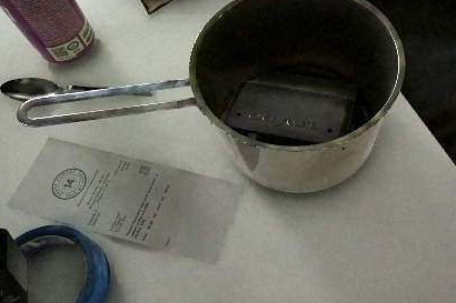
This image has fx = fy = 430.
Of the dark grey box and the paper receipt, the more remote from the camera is the paper receipt.
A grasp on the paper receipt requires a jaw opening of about 7.9 cm.
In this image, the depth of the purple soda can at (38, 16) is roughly 42.3 cm.
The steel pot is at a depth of 44.0 cm.
